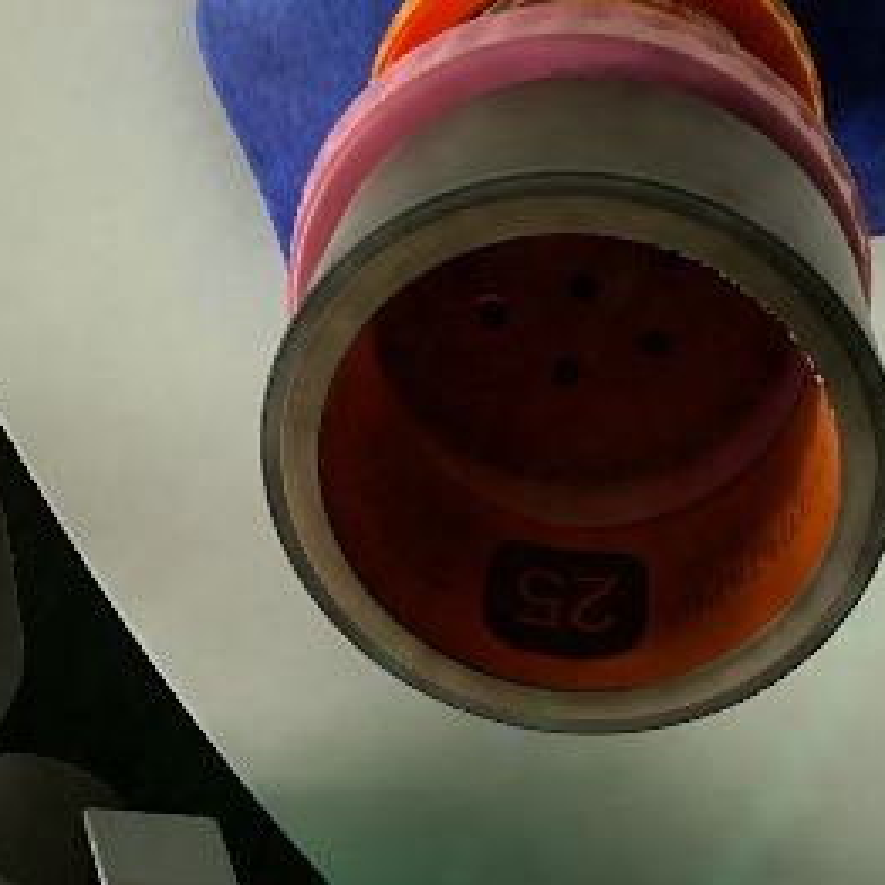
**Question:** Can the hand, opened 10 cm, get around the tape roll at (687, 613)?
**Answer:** yep

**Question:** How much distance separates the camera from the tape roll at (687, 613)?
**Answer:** around 5.7 in

